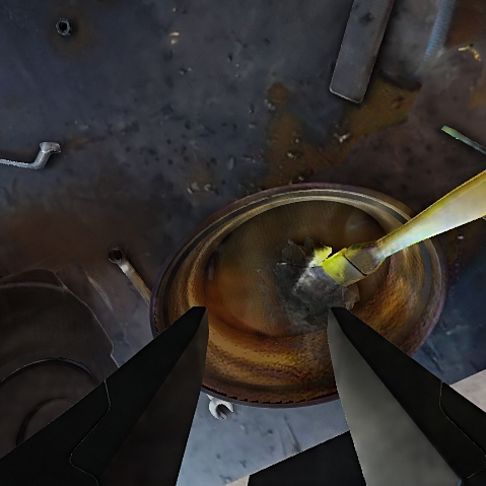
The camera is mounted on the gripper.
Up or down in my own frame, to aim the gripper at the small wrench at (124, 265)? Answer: For pointing at the small wrench at (124, 265), the required vertical shift in the tool frame is down.
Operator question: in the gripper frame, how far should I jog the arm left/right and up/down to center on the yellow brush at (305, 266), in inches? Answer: Aligning the claw with the yellow brush at (305, 266) in gripper coordinates takes 1.1 inches right and 1.5 inches down.
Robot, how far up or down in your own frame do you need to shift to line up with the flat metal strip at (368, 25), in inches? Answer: Jog 4.4 inches up.
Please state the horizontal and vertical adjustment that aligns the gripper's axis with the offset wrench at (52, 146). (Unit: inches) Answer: Shift it 6.5 inches left and 1.4 inches up.
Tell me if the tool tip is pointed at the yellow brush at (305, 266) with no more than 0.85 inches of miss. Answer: No
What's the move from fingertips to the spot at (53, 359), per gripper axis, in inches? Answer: Travel 4.8 inches left, 3.0 inches down and 2.6 inches forward.
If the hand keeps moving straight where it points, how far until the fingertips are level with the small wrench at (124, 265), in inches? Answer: About 5.8 inches, forward only.
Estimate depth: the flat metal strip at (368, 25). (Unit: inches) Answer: I'd say 7.7 inches.
